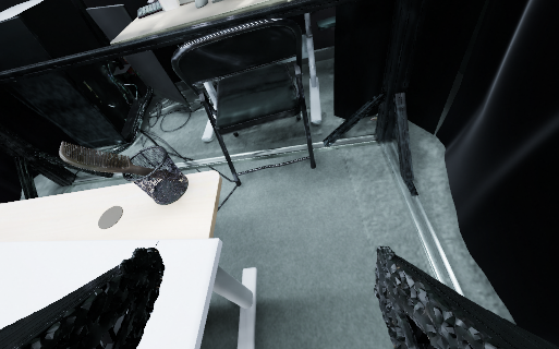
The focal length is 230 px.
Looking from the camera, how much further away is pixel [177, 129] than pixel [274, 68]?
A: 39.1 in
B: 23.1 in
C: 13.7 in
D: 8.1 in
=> B
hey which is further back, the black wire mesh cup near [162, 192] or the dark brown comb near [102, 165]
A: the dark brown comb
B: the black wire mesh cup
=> B
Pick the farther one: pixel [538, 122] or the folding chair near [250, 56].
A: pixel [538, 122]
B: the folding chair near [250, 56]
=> B
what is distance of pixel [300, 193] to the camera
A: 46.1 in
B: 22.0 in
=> A
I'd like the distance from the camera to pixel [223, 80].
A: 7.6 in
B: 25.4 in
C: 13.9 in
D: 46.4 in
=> D
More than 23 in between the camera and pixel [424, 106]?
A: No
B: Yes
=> B
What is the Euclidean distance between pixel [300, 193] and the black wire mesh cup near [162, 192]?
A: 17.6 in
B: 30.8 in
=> B
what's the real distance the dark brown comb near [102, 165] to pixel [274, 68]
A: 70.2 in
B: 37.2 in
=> B
